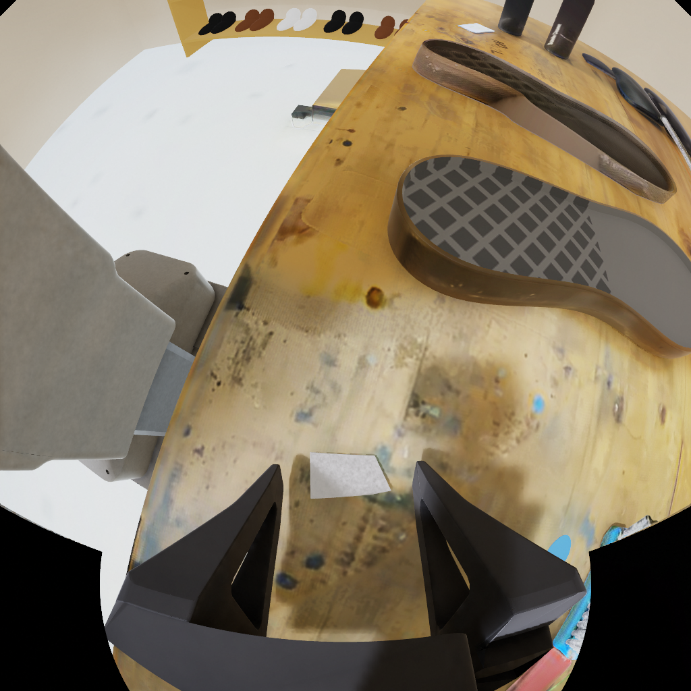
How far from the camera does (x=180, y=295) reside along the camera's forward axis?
1.890 ft

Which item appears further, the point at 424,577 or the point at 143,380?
the point at 143,380

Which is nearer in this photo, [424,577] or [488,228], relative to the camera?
[424,577]

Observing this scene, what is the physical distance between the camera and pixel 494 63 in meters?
0.20

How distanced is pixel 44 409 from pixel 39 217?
13.4 cm

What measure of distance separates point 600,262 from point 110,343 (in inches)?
14.08

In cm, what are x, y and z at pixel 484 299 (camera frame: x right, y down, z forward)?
(6.9, -2.3, 15.2)

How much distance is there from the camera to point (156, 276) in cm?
56.4

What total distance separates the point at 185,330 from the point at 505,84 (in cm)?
66.0

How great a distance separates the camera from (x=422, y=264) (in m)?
0.14

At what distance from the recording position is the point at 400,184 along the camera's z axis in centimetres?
13.9

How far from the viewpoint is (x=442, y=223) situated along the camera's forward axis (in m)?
0.14

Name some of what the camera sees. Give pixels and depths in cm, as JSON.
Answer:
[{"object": "shoe sole", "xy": [451, 225], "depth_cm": 14.1}, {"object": "dark bottle", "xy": [559, 46], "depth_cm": 24.7}]

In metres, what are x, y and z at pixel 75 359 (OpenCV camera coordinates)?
(-0.204, 0.010, 0.189)

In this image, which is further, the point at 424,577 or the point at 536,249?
the point at 536,249

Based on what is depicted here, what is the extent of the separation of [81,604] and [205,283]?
71.8cm

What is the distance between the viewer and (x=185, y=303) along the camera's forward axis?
590mm

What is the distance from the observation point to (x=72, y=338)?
182mm
